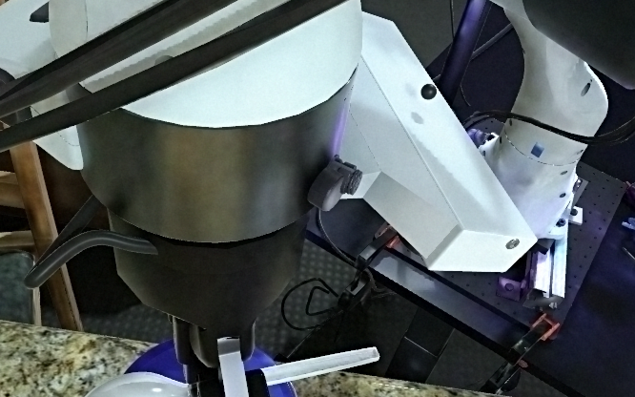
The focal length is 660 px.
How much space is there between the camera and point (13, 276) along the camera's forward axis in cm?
102.1

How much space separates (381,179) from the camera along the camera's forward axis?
22.6 cm

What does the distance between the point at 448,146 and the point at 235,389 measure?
124 mm

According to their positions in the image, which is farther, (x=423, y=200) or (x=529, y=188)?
(x=529, y=188)

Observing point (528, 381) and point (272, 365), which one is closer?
point (272, 365)

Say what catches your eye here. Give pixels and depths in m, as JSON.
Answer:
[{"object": "white spoon", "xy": [116, 396], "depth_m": 0.337}]

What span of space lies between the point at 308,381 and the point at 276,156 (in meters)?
0.453

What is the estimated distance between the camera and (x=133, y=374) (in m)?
0.354

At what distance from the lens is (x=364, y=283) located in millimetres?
1021

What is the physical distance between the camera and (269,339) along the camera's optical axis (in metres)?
1.727

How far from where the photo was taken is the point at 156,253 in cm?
21.4

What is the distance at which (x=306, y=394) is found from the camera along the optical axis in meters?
0.585

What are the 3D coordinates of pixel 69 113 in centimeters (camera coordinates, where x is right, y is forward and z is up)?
(-5.1, 13.5, 1.7)

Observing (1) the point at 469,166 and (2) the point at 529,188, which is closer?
(1) the point at 469,166

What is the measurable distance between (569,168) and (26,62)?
82.1 centimetres

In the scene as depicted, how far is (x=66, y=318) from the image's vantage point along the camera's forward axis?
1.274m

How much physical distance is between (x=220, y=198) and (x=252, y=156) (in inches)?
0.67

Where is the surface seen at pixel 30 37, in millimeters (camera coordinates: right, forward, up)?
(-88, 202, 49)
